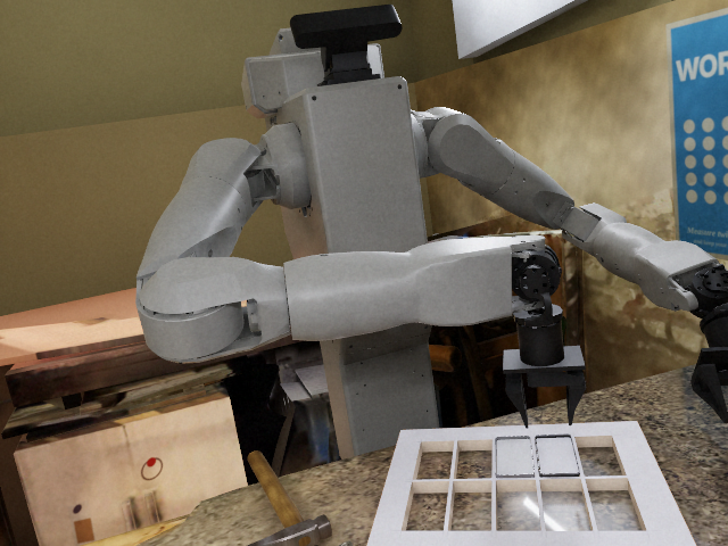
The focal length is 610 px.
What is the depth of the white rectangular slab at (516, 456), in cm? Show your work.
Physical span ≈ 4.8 cm
Endpoints: (497, 456), (532, 456)
Span in the image = 532 - 497 = 35 px
Distance = focal length · physical span / span in the image = 610 · 4.8 / 35 = 83.7 cm
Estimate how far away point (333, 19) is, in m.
0.96
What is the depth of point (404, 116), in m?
1.04
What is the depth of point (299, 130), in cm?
107.3
